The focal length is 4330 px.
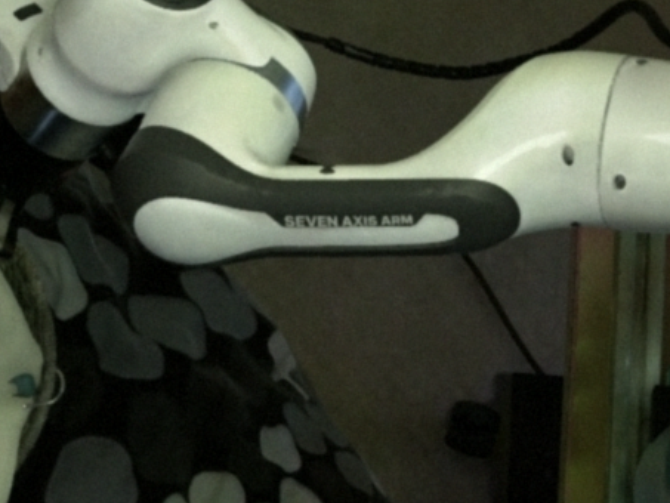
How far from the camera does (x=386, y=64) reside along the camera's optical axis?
9.952 feet

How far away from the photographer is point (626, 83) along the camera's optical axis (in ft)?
8.82

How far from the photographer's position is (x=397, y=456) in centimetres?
425.6

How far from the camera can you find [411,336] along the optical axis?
4.30m

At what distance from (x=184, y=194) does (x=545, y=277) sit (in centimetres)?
165.4

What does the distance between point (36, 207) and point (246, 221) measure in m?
0.85

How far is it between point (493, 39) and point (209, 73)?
5.476 ft

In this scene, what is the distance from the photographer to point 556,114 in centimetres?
268.8

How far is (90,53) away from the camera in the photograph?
2.76 meters

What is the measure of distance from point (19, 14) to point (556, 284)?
1.55 metres

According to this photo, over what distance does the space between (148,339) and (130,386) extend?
0.238 ft

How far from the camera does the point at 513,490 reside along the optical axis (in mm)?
4157

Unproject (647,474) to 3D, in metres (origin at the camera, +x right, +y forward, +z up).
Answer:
(0.242, 3.364, -0.173)

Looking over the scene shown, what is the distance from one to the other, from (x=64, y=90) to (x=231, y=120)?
126 millimetres

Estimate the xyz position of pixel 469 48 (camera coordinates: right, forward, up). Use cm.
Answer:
(13.7, 440.1, 20.6)

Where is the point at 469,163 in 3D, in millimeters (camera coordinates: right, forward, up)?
(83, 2687, 55)

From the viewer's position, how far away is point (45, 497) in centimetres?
339.9

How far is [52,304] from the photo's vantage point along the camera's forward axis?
3.47m
